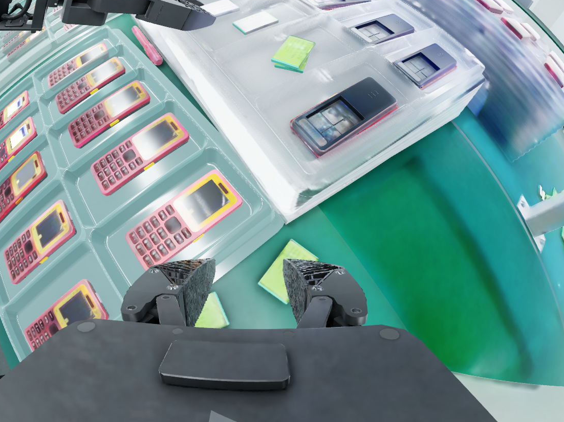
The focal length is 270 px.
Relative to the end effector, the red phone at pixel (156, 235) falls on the left.
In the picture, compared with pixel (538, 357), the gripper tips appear higher.
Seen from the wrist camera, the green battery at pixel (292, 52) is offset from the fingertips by 4.7 cm right.
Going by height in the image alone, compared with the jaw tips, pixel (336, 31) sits higher.
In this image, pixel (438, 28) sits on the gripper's right.
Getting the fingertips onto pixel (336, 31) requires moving 11.2 cm right, 26.3 cm up and 13.7 cm forward.
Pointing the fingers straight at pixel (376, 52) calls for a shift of 15.1 cm right and 21.8 cm up.
